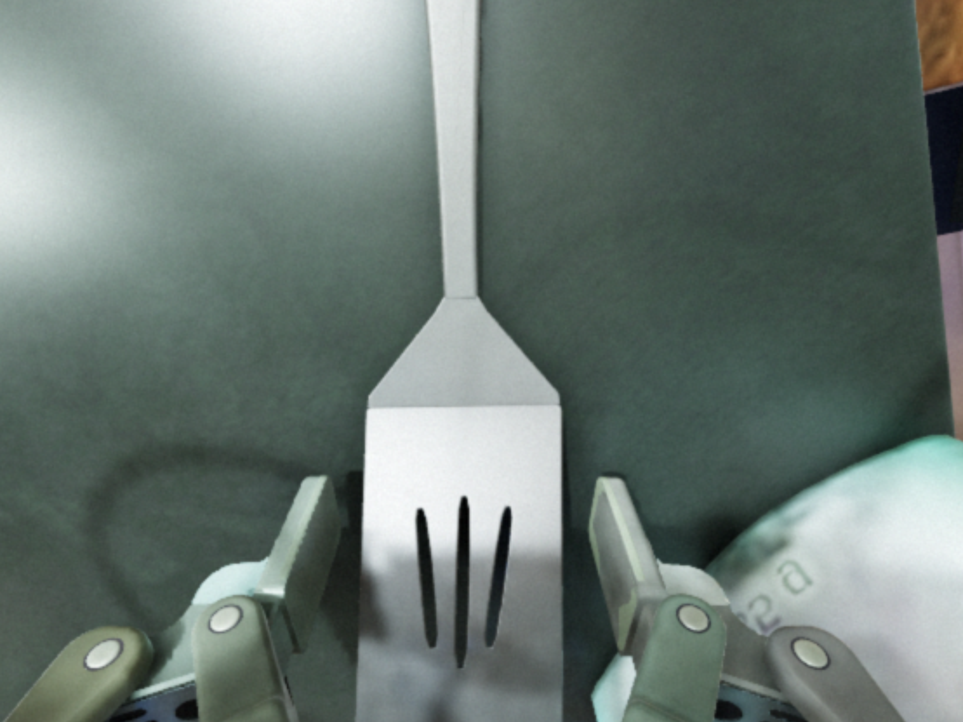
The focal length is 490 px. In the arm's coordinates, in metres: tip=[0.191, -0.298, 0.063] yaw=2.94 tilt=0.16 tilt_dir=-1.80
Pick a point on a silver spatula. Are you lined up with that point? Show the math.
Silver spatula: pixel (419, 418)
Spot straight below the gripper: (465, 469)
Error right in the picture: about -0.012 m
Error up in the picture: about 0.019 m
Picture right, in the arm's axes = (cos(yaw), sin(yaw)) = (cos(2.94), sin(2.94)) = (-0.980, 0.200)
Picture up, in the arm's axes = (-sin(yaw), cos(yaw)) = (-0.200, -0.980)
Move = error right * picture right + error up * picture up = -0.012 * (-0.980, 0.200) + 0.019 * (-0.200, -0.980) = (0.008, -0.021) m
Target = tip + move = (0.191, -0.298) + (0.008, -0.021) = (0.199, -0.319) m
Length of the move = sqrt(0.008^2 + (-0.021)^2) = 0.022 m
Lined up (within 0.02 m)? 0.022 >= 0.02, so no
